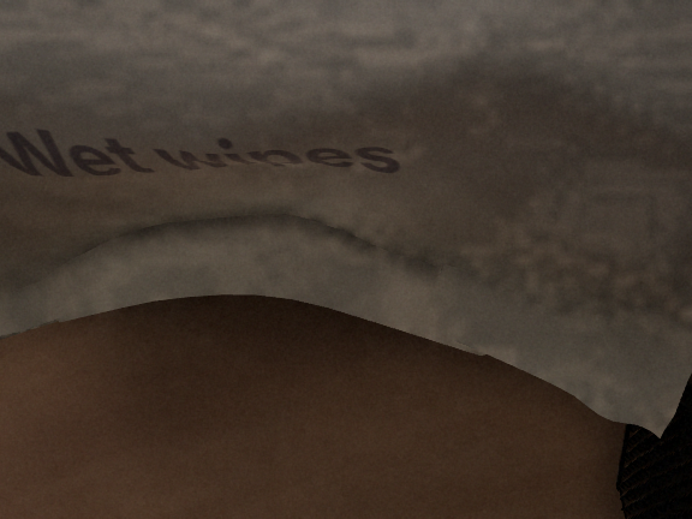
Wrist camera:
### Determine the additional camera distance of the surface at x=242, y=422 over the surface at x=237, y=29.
7.7 centimetres

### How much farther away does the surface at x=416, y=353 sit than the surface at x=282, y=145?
6.0 centimetres

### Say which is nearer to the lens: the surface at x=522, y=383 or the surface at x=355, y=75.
The surface at x=355, y=75

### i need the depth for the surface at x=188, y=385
15.9 centimetres

